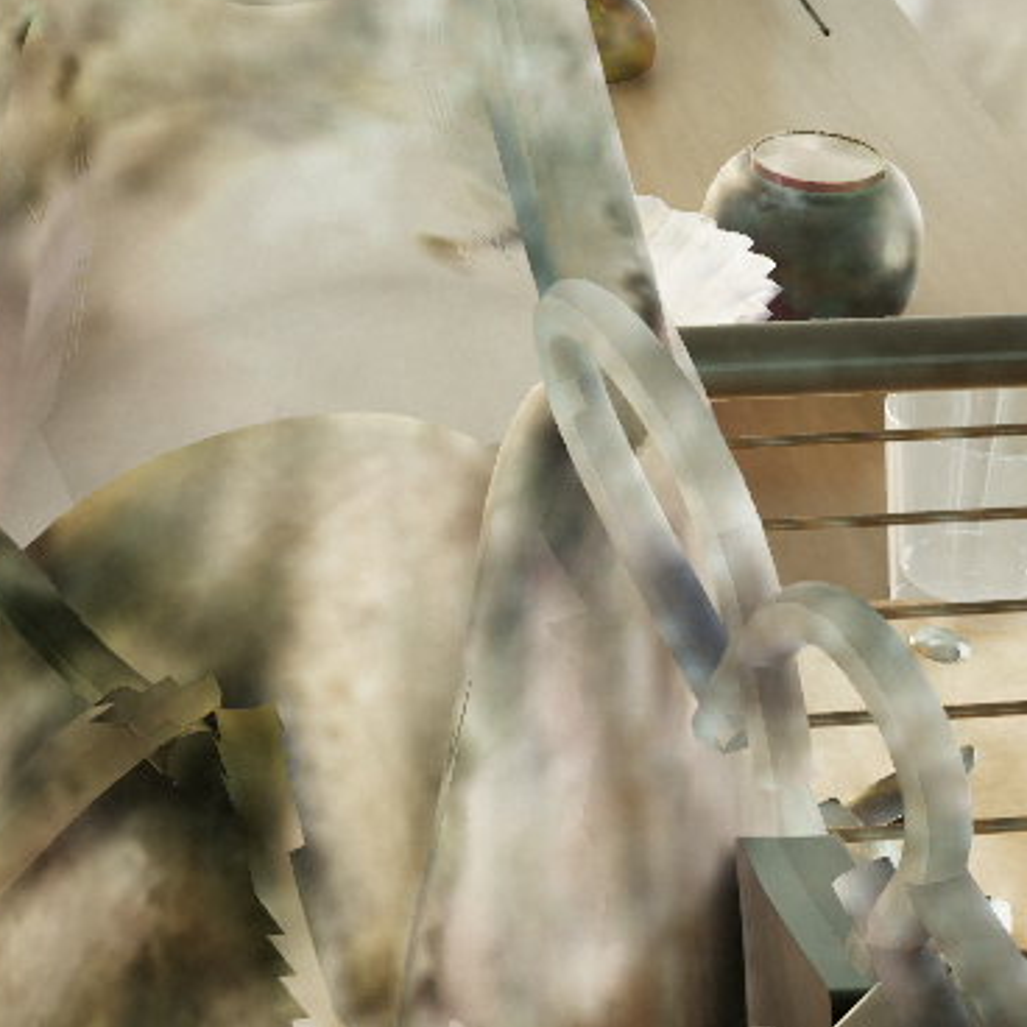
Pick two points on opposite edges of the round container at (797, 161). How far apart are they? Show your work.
Actual size ≈ 4.1 cm
Edges: (750, 161), (883, 161)
Apparent size = 883 - 750 = 133 px
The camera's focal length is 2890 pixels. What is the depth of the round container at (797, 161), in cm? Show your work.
Distance = focal length * actual size / apparent size = 2890 * 4.1 / 133 = 89.1 cm
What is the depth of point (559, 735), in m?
0.175
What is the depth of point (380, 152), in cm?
27.5
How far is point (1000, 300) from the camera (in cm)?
92.3
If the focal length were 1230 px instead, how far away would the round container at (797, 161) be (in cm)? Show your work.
Distance = focal length * actual size / apparent size = 1230 * 4.1 / 133 = 37.9 cm
